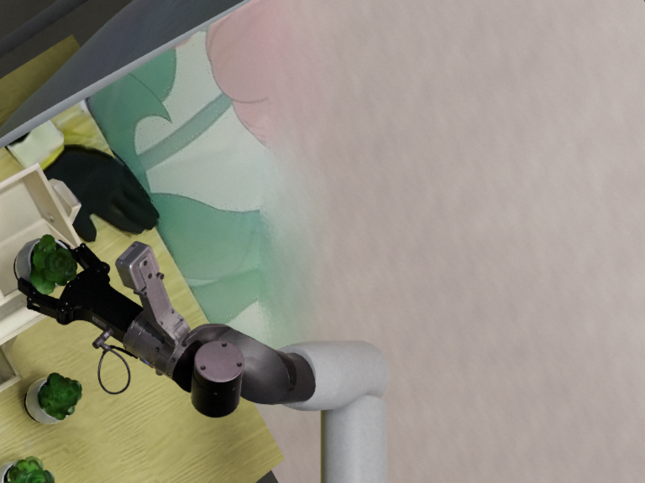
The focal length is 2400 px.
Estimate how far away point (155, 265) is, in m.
2.733
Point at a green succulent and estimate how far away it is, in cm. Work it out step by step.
Position in the image: (47, 258)
Edges: (26, 242), (58, 286)
Apparent span = sqrt((58 - 26)^2 + (286 - 242)^2) = 54 px
Real span ≈ 6.6 cm
Depth = focal length * real span / apparent span = 2400 * 6.6 / 54 = 293.3 cm
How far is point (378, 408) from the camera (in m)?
3.018
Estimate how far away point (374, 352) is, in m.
3.045
